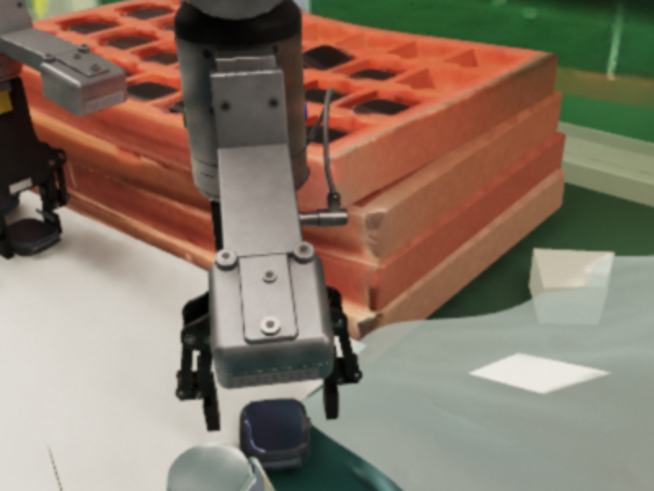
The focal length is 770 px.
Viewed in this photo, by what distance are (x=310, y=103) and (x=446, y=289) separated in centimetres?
18.4

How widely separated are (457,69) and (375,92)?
0.088m

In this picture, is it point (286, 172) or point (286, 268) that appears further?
point (286, 172)

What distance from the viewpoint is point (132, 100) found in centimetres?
64.5

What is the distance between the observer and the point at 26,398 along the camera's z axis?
513mm

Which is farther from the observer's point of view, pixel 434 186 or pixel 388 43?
pixel 388 43

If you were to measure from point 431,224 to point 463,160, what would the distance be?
60 mm

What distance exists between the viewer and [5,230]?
0.659 metres

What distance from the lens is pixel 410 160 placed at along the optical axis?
1.852 ft

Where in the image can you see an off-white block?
[552,261]

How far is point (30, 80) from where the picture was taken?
0.719 meters

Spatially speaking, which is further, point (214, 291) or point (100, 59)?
point (100, 59)

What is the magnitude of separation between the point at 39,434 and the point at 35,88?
1.197ft

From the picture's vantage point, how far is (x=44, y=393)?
0.516m

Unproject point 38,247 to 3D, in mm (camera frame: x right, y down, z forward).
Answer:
(-249, 1, 670)

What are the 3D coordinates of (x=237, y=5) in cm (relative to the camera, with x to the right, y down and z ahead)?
(-3.6, -9.6, 31.3)

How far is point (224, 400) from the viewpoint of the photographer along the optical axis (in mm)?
504

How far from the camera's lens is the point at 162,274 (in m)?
0.643
